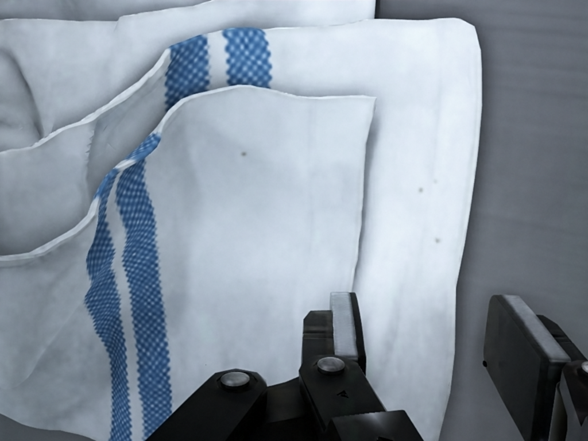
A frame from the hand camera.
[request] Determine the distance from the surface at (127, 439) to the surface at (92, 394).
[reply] 0.8 inches
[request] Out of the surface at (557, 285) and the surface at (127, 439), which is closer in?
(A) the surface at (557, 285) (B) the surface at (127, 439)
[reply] A
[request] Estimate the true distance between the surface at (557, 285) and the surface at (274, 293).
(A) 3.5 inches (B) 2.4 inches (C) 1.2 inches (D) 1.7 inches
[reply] A
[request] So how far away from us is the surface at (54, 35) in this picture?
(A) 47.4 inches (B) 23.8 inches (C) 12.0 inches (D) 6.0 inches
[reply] D
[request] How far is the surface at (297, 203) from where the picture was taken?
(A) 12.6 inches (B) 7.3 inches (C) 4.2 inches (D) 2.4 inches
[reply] B
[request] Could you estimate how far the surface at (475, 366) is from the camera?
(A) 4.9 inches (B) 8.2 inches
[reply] B
